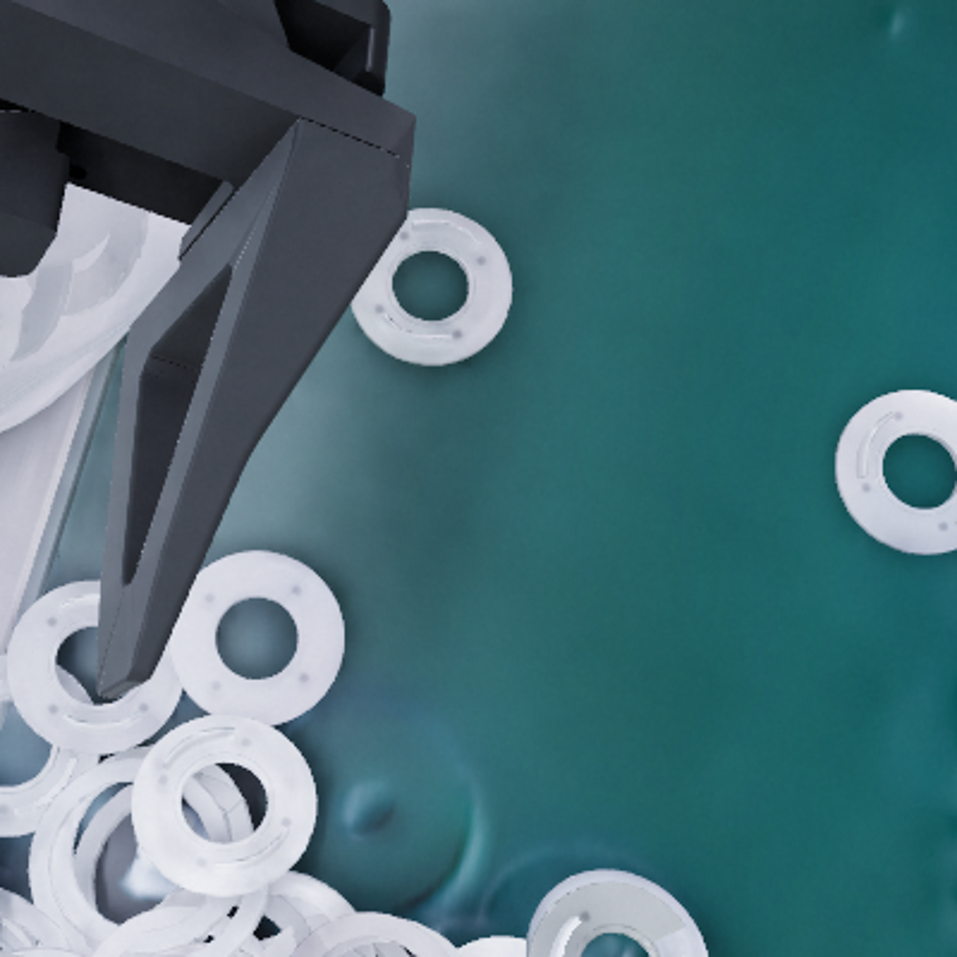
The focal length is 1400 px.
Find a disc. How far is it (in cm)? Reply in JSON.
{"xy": [903, 410], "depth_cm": 38.9}
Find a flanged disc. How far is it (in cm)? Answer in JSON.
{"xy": [678, 943], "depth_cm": 35.2}
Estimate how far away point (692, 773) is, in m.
0.369
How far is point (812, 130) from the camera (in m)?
0.409
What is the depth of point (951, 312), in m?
0.398
